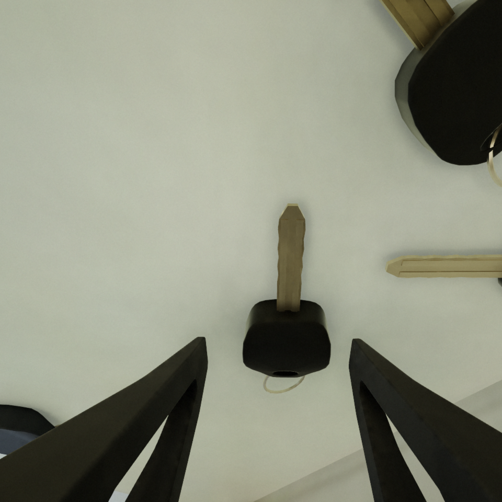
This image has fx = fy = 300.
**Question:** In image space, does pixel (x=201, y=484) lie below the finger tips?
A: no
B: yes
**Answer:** B

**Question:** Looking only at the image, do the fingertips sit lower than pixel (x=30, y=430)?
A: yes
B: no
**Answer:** B

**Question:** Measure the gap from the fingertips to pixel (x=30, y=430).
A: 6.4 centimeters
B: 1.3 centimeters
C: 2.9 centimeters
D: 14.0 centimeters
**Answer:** D

